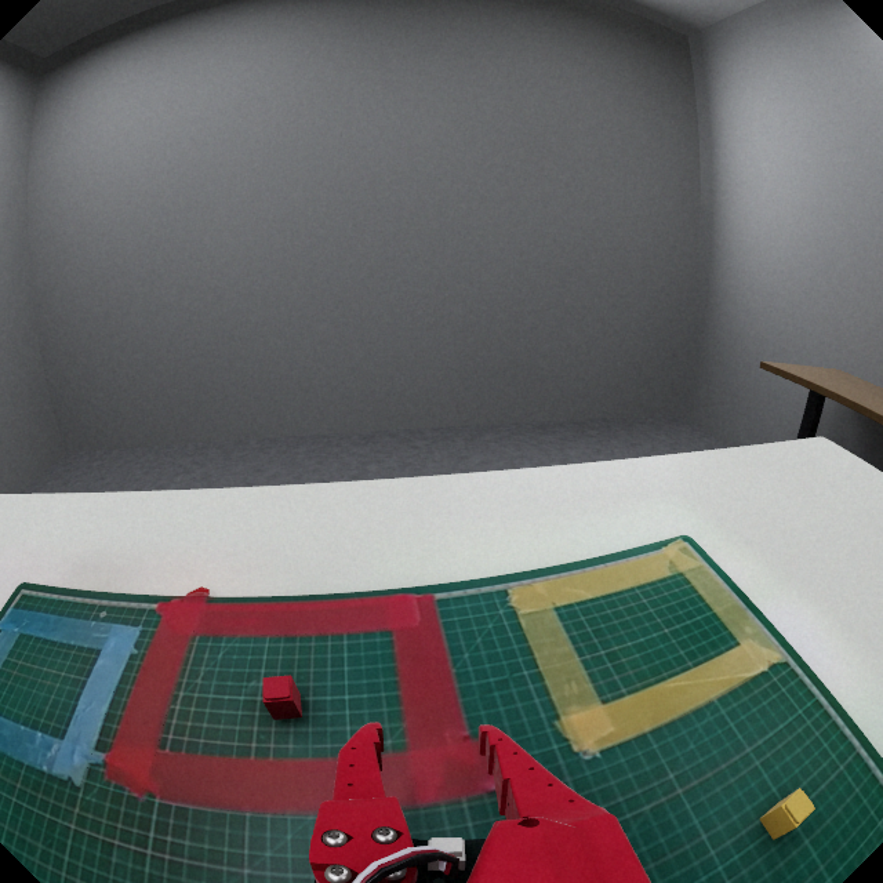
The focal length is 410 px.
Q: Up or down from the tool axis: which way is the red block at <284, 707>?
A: Down.
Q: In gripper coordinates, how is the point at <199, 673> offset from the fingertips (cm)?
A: Left 14.1 centimeters, down 2.7 centimeters and forward 6.3 centimeters.
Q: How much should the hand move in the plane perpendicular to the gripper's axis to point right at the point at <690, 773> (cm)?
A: Right 12.6 centimeters and down 5.7 centimeters.
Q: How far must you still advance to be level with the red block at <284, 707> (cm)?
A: 4.1 centimeters.
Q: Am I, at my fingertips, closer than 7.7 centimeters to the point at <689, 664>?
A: No.
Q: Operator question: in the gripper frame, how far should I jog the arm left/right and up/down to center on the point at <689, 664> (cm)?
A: Right 15.3 centimeters and down 2.4 centimeters.
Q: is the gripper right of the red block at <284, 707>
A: Yes.
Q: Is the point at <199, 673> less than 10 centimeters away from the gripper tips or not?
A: No.
